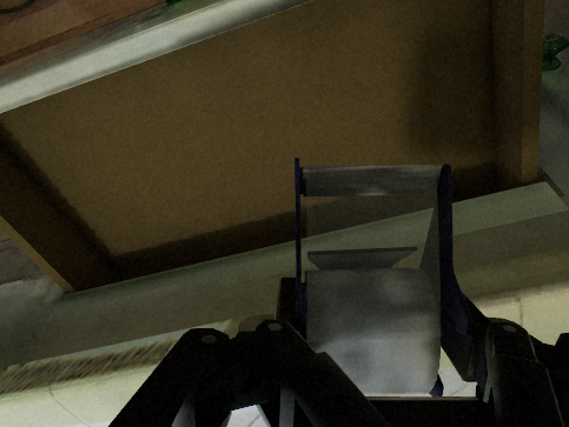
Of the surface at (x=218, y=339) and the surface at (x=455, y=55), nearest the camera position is the surface at (x=218, y=339).
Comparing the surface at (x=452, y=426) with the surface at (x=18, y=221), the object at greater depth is the surface at (x=18, y=221).
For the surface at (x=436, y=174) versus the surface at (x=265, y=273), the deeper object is the surface at (x=265, y=273).
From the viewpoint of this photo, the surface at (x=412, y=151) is 355 millimetres away.
